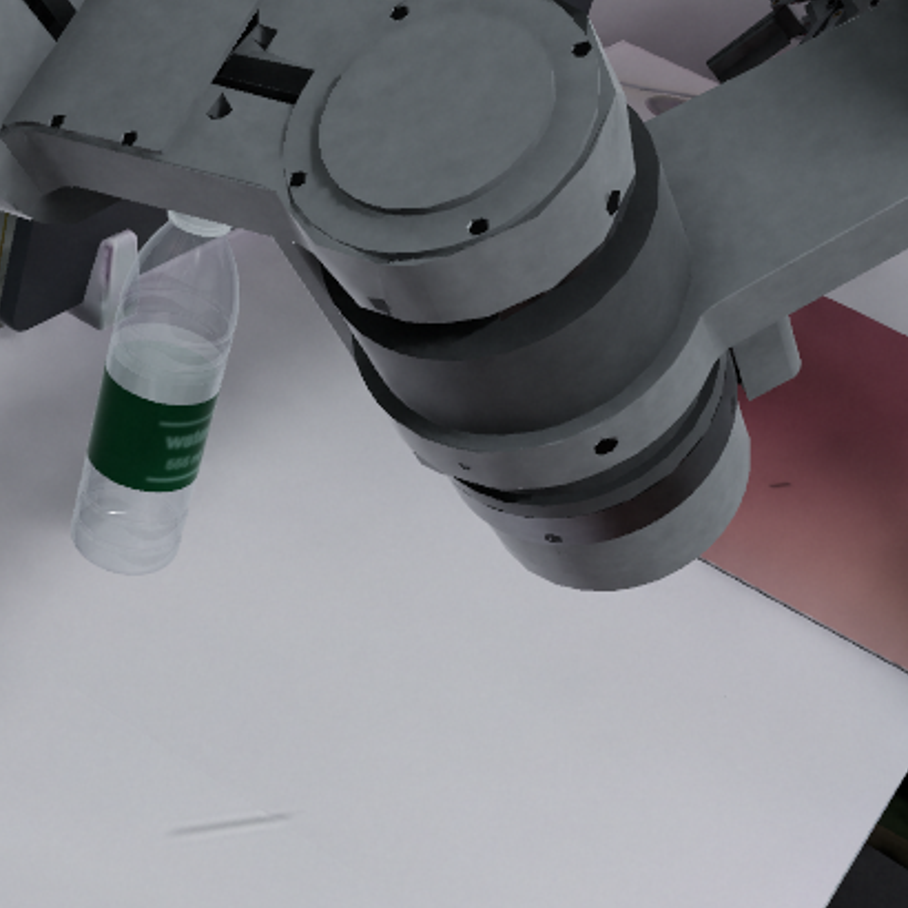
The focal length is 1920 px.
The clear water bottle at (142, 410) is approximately 6 cm in width.
